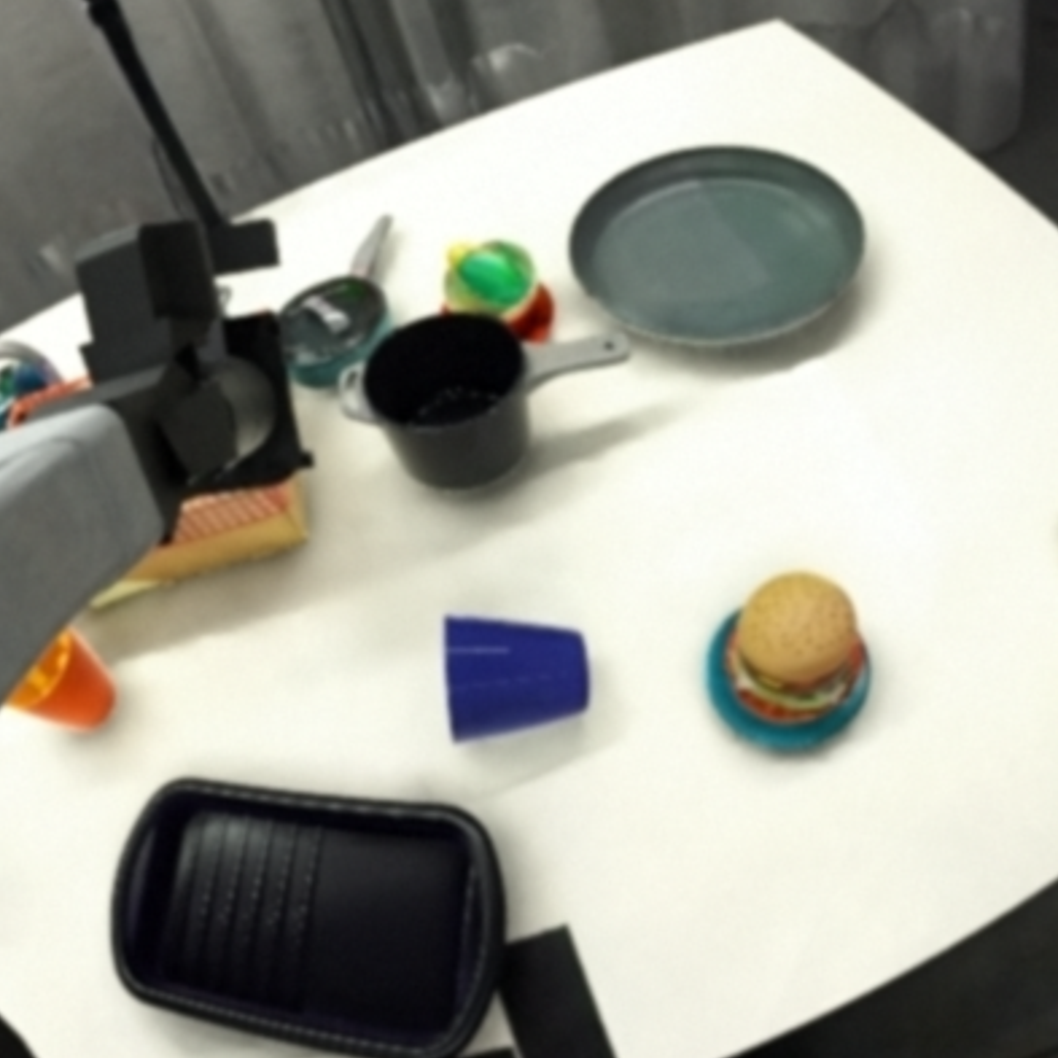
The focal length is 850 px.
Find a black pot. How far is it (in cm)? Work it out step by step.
Position in the image: (480, 391)
Edge pixels: (426, 315), (532, 426)
Span in the image = √((532 - 426)² + (426 - 315)²) = 153 px
Physical span ≈ 11.3 cm
Depth = focal length · physical span / span in the image = 850 · 11.3 / 153 = 62.8 cm
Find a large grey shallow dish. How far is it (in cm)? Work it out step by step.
Position in the image: (687, 235)
Edge pixels: (568, 247), (864, 247)
Span in the image = 864 - 568 = 296 px
Physical span ≈ 25.0 cm
Depth = focal length · physical span / span in the image = 850 · 25.0 / 296 = 71.8 cm
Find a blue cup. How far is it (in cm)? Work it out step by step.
Position in the image: (550, 679)
Edge pixels: (444, 679), (589, 679)
Span in the image = 589 - 444 = 145 px
Physical span ≈ 8.1 cm
Depth = focal length · physical span / span in the image = 850 · 8.1 / 145 = 47.5 cm
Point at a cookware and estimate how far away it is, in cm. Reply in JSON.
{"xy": [359, 300], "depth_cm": 73.7}
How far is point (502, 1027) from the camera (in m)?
0.38
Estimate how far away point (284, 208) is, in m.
0.92
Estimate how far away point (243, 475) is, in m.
0.48
